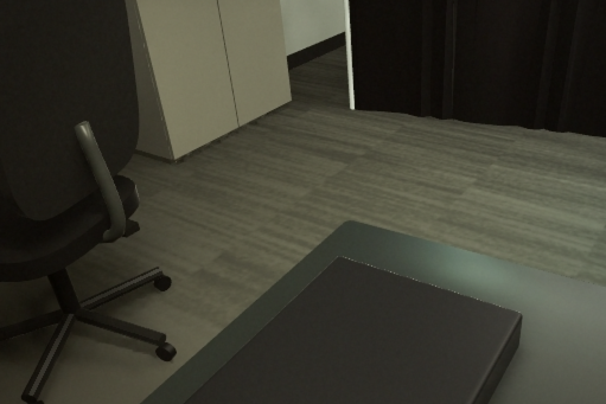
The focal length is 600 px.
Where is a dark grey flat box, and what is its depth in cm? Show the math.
Location: (356, 350)
Opposite edges: (222, 364), (508, 364)
Size in the image = 508 − 222 = 286 px
Real size ≈ 32.2 cm
Distance from the camera = focal length × real size ÷ size in the image = 600 × 32.2 ÷ 286 = 67.6 cm
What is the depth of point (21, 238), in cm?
151.9
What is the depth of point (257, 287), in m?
2.106
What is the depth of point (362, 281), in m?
0.793
